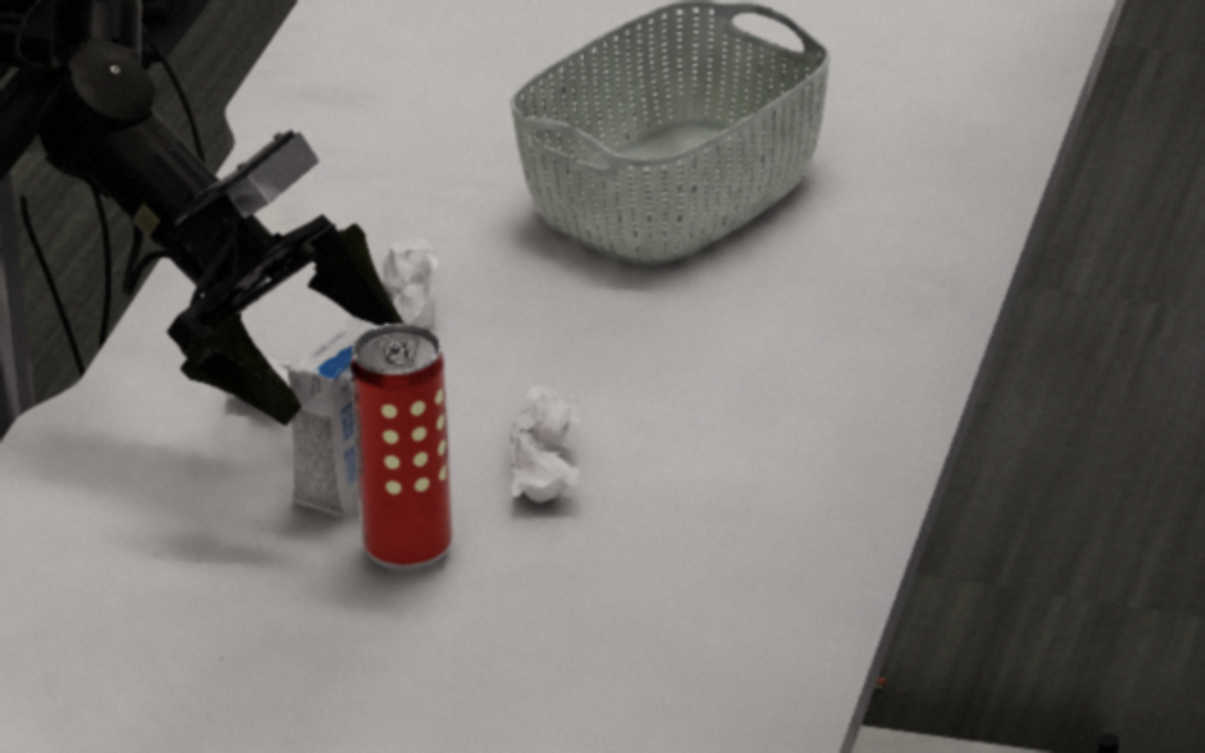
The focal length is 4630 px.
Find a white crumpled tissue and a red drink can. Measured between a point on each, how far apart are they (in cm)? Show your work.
White crumpled tissue: at (537, 428), depth ≈ 294.5 cm
Red drink can: at (403, 368), depth ≈ 278.9 cm
Difference in the image plane ≈ 8.7 cm
Depth difference = 294.5 - 278.9 = 15.6 cm
Total distance = √(difference in the image plane² + depth difference²) = √(8.7² + 15.6²) = 17.9 cm
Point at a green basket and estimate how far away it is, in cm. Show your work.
Pixel: (646, 196)
Edge pixels: (534, 204), (826, 47)
Apparent size = √((826 - 534)² + (204 - 47)²) = 332 px
Real size ≈ 23.4 cm
Distance from the camera = focal length · real size / apparent size = 4630 · 23.4 / 332 = 326.3 cm
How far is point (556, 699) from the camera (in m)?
2.746
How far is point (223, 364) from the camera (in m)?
2.856
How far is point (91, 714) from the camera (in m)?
2.745
